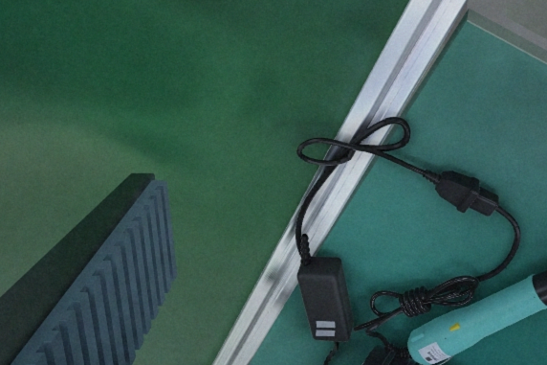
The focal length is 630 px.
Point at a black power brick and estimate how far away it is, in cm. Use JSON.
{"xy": [323, 314], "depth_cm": 70.0}
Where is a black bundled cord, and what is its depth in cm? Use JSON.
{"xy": [408, 300], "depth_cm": 68.0}
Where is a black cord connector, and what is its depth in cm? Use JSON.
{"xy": [454, 191], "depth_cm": 59.6}
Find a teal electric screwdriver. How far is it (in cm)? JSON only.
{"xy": [529, 293], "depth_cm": 63.5}
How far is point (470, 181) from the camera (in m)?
0.600
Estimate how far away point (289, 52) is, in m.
0.580
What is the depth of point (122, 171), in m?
0.696
